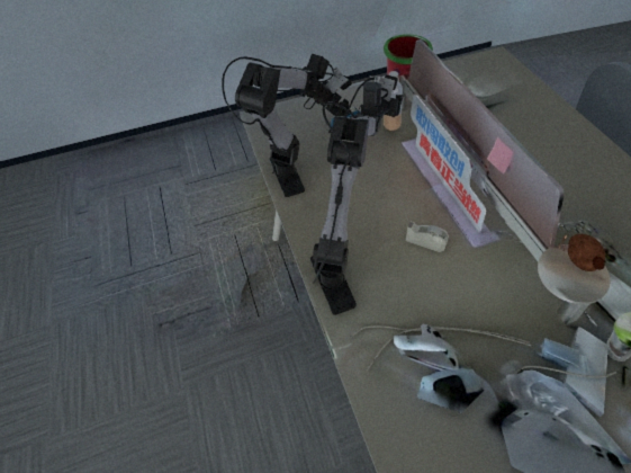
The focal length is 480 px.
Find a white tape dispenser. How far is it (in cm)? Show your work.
Pixel: (421, 231)
Opposite edges: (407, 229), (446, 242)
Apparent span = sqrt((446 - 407)**2 + (242 - 229)**2) = 41 px
True span ~ 11.8 cm
Distance from the camera = focal length * true span / apparent span = 480 * 11.8 / 41 = 138.1 cm
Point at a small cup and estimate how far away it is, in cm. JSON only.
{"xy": [624, 340], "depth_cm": 109.2}
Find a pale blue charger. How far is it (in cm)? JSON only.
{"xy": [550, 348], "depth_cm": 116.8}
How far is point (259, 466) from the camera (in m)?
1.708
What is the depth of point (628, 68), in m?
1.785
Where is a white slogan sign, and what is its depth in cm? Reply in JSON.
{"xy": [444, 177], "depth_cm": 154.9}
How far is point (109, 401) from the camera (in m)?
1.870
